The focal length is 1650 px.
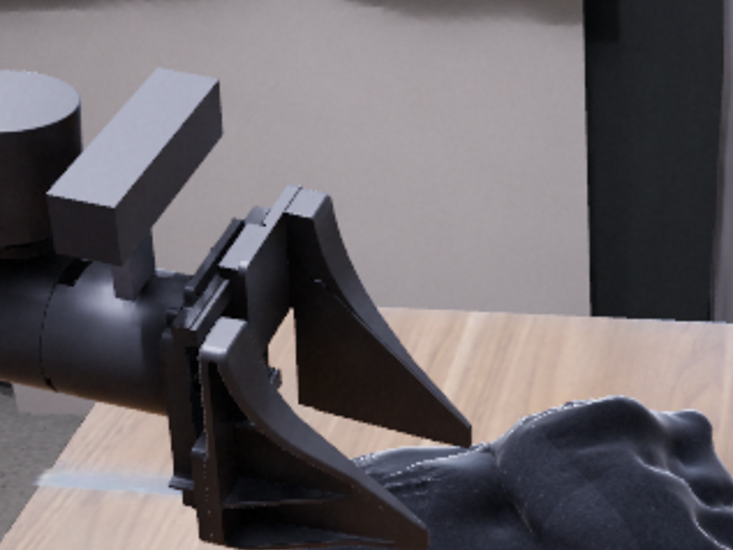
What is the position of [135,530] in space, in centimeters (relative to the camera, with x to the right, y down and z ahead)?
(-12.9, 14.4, 94.4)

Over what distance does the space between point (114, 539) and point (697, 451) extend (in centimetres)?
32.8

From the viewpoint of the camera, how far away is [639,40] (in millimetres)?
2188

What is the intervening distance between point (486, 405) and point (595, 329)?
0.11 m

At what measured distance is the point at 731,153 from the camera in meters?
2.27

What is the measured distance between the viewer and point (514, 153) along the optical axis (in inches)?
89.80

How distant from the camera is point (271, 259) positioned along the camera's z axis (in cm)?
65.0

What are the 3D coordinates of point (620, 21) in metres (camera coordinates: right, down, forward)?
(0.336, -0.336, 2.179)

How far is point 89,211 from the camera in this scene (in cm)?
57.8

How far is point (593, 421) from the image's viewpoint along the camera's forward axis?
2.784 ft

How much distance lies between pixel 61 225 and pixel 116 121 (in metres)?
0.05

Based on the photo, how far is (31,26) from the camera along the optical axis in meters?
2.36

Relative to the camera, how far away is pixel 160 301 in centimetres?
64.5

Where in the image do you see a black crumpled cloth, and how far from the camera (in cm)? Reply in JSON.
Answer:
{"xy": [505, 525], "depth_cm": 83.4}

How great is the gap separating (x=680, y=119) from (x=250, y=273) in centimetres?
168.0
